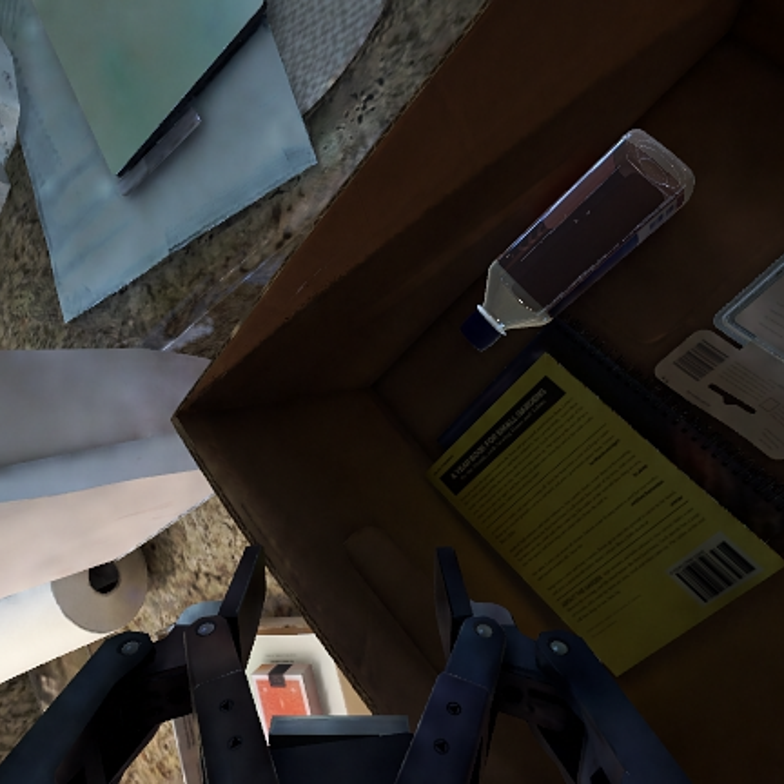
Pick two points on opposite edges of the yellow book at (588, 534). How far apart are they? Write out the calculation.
Physical size ~ 13.9 cm
Edges: (534, 589), (666, 457)
Size in the image = sqrt((666 - 534)**2 + (589 - 457)**2) = 187 px
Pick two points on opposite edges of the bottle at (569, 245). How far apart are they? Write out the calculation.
Physical size ~ 6.1 cm
Edges: (542, 215), (599, 277)
Size in the image = sqrt((599 - 542)**2 + (277 - 215)**2) = 84 px
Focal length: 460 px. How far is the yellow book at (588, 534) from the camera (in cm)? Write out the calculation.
Distance from the camera = focal length * physical size / size in the image = 460 * 13.9 / 187 = 34.2 cm
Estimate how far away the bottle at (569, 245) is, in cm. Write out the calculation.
Distance from the camera = focal length * physical size / size in the image = 460 * 6.1 / 84 = 33.4 cm
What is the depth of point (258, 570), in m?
0.162
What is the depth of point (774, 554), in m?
0.301
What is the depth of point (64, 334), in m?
0.489
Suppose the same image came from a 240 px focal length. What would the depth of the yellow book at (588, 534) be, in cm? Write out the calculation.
Distance from the camera = focal length * physical size / size in the image = 240 * 13.9 / 187 = 17.8 cm
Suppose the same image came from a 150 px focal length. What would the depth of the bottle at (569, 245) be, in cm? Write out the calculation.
Distance from the camera = focal length * physical size / size in the image = 150 * 6.1 / 84 = 10.9 cm
